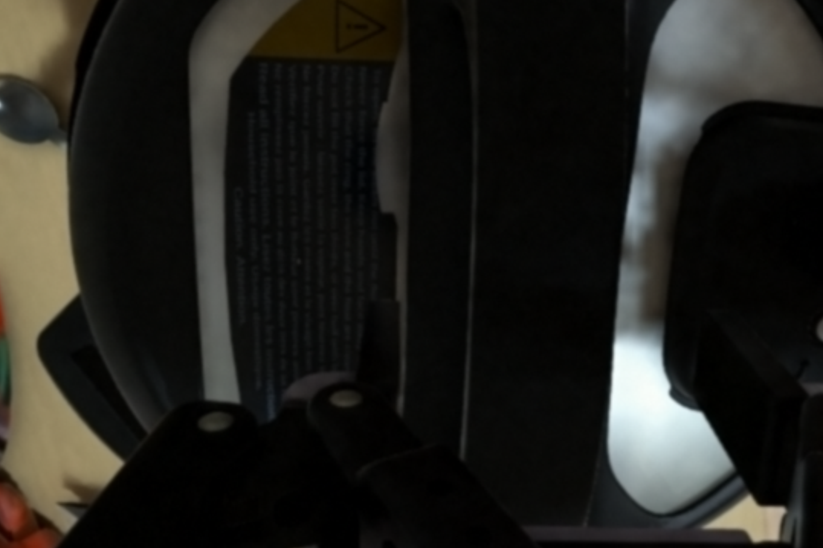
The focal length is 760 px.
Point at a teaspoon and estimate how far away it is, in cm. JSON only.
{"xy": [20, 116], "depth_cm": 46.6}
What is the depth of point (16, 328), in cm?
50.5
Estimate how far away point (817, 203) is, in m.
0.206
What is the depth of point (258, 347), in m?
0.221
